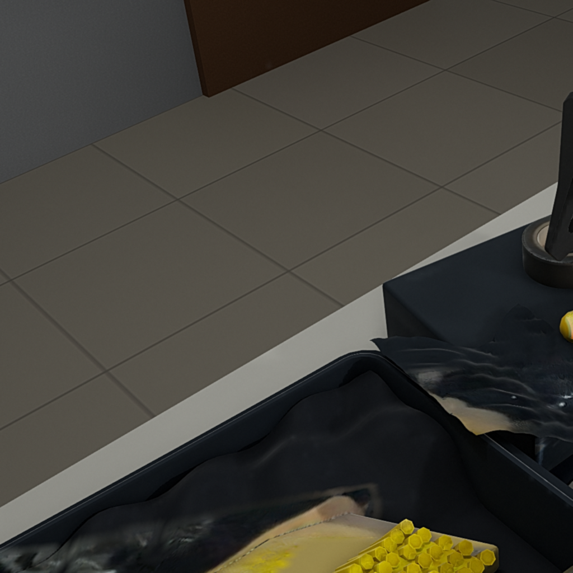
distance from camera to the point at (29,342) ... 1.94 m.
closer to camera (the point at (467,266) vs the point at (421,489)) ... The point at (421,489).
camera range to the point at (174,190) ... 2.34 m.
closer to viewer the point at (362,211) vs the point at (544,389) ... The point at (544,389).
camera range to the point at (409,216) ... 2.11 m.
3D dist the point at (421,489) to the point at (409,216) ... 1.66 m.
